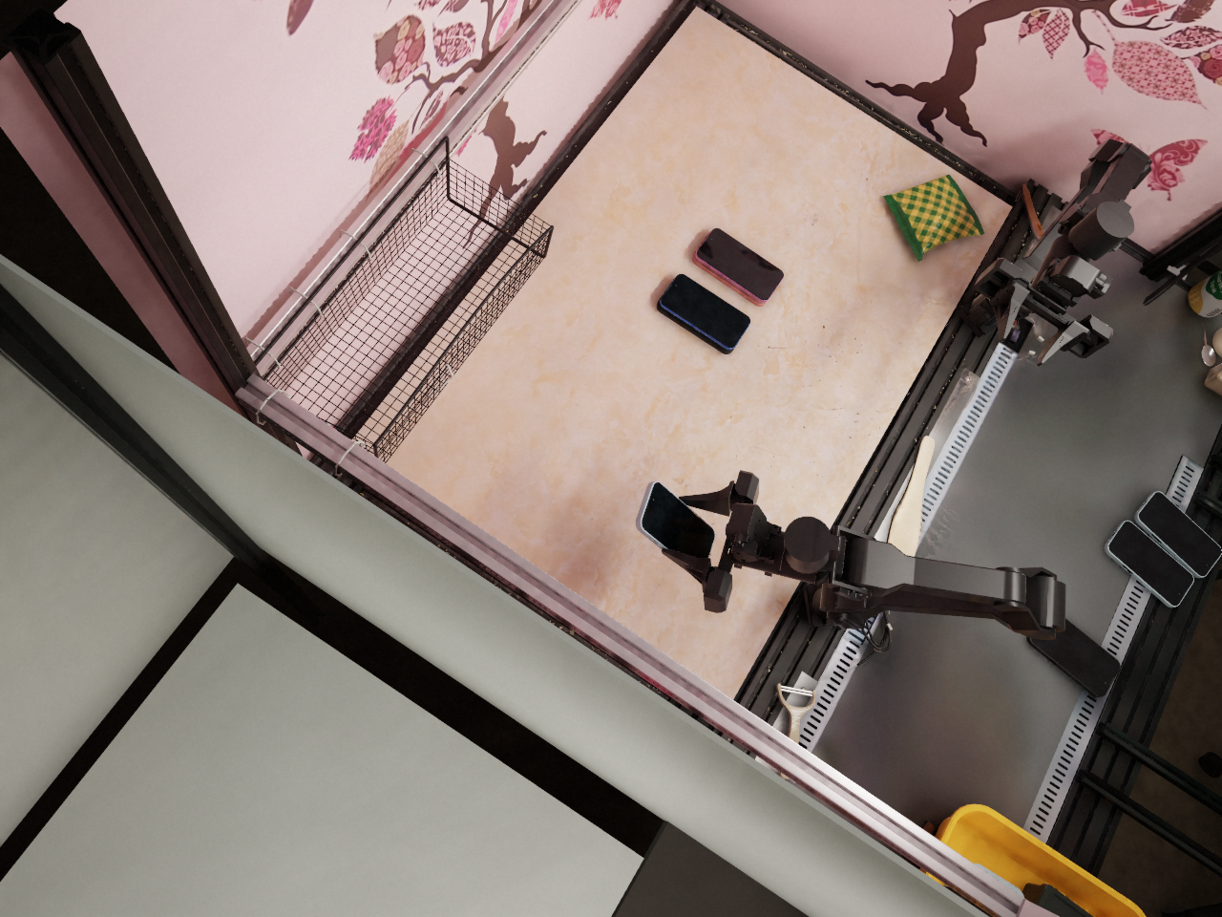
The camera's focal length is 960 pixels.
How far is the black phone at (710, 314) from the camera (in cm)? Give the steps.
Actual span ≈ 14.7 cm
Edge pixels: (668, 287), (742, 336)
Span in pixels = √((742 − 668)² + (336 − 287)²) = 89 px
Depth = focal length × actual span / span in pixels = 960 × 14.7 / 89 = 158.6 cm
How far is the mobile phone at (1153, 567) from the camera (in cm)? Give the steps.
Actual span ≈ 15.3 cm
Edge pixels: (1113, 532), (1185, 595)
Span in pixels = √((1185 − 1113)² + (595 − 532)²) = 96 px
Depth = focal length × actual span / span in pixels = 960 × 15.3 / 96 = 153.0 cm
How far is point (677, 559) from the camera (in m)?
1.261
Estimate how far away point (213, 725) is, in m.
1.319
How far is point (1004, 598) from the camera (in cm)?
118.7
